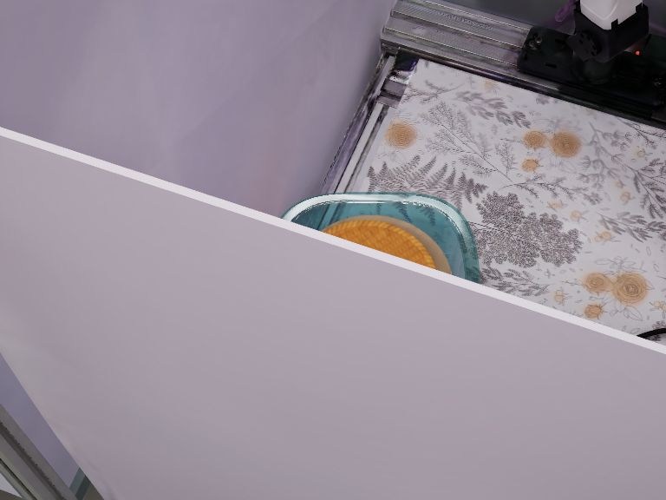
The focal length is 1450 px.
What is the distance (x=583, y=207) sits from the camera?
6.068 feet

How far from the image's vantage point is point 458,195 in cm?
187.3

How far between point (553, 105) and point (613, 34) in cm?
16.4

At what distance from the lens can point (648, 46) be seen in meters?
1.953

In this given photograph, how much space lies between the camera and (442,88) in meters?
1.950

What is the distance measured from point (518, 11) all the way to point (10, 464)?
100.8cm

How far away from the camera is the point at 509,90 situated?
194.0cm

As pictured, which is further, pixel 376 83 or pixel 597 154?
pixel 376 83

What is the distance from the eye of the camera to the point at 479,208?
1.862 meters

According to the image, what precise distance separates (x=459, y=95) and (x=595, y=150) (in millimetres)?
197

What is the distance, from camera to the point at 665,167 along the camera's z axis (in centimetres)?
186.6

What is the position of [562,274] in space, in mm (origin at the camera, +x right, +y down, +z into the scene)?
(286, 31, 1809)

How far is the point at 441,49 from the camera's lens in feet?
6.543

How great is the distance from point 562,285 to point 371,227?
0.248 meters

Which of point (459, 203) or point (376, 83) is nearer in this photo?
point (459, 203)

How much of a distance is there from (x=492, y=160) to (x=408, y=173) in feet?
0.360

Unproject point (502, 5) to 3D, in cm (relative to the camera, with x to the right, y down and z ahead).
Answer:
(23.5, -33.8, 200.8)

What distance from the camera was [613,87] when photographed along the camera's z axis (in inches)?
75.41

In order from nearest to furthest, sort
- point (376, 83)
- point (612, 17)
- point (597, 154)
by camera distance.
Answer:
point (612, 17) → point (597, 154) → point (376, 83)

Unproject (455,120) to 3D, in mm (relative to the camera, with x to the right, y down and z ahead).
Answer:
(163, -172, 1926)

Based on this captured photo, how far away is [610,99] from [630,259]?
24.0 centimetres

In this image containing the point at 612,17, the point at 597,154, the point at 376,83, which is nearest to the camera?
the point at 612,17

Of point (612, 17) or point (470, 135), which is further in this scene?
point (470, 135)
